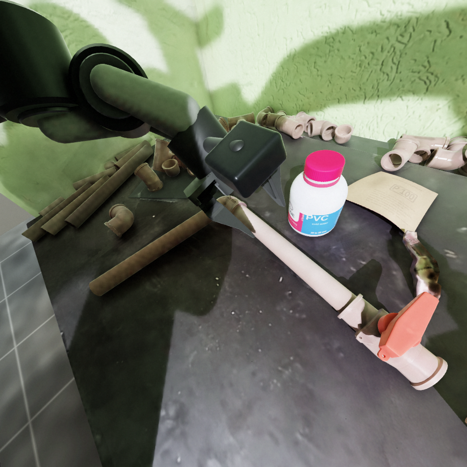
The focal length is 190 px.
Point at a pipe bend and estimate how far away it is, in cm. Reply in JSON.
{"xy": [404, 152], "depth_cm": 31.3}
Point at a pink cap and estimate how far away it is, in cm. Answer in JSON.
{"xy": [321, 165], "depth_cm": 21.2}
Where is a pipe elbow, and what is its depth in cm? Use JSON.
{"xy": [324, 128], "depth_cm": 42.5}
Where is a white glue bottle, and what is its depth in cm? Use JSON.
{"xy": [315, 203], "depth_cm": 23.0}
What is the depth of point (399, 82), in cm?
34.4
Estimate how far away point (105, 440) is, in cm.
19.2
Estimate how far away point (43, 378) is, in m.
0.92
